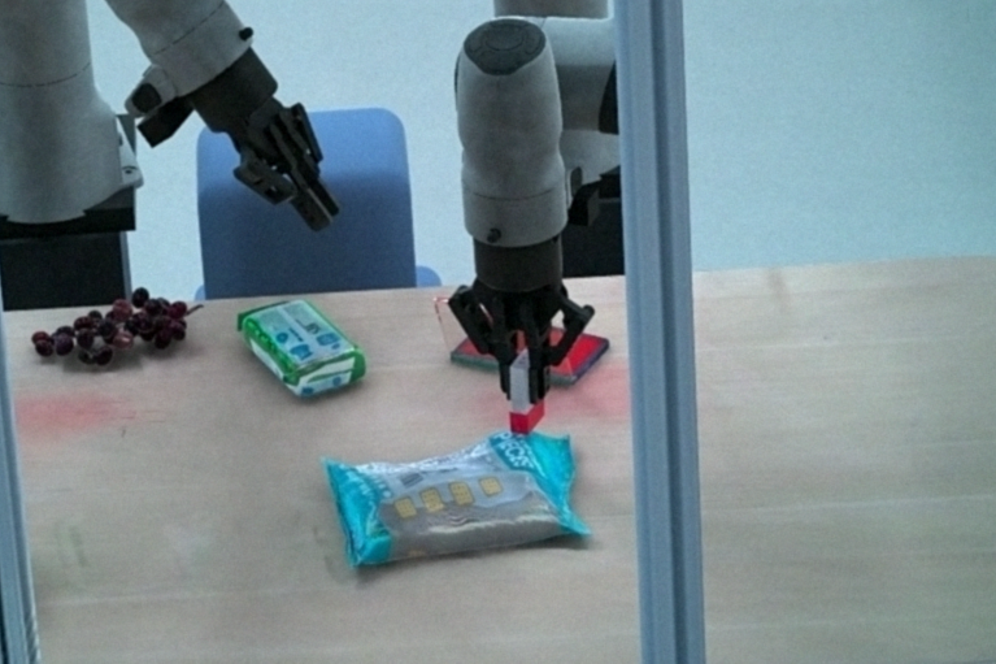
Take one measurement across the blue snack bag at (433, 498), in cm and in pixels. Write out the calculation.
True size ≈ 21.4 cm
Edges: (339, 512), (573, 479)
Apparent size = √((573 - 339)² + (512 - 479)²) = 236 px
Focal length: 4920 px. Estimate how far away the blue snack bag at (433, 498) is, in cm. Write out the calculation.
Depth = focal length × true size / apparent size = 4920 × 21.4 / 236 = 446.1 cm
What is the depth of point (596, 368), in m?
4.47
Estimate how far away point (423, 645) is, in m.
4.08
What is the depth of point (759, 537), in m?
4.21
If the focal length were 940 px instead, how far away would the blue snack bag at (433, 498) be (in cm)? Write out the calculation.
Depth = focal length × true size / apparent size = 940 × 21.4 / 236 = 85.2 cm
